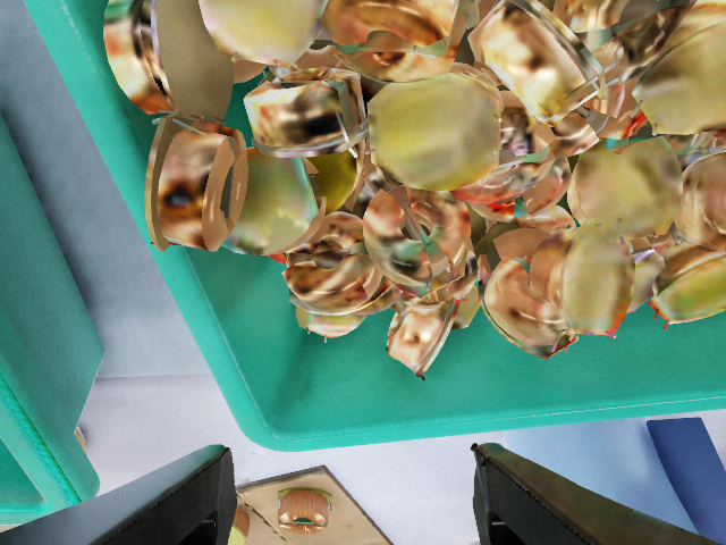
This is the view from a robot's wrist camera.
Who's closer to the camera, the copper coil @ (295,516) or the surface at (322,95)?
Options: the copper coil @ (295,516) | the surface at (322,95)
the surface at (322,95)
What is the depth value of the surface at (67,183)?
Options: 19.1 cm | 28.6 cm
19.1 cm
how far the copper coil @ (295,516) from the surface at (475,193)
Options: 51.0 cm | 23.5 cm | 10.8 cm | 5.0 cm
23.5 cm
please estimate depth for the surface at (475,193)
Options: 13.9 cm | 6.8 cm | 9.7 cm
13.9 cm
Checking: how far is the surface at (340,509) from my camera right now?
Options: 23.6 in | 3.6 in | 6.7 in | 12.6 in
12.6 in
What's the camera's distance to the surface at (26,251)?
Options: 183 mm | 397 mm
183 mm
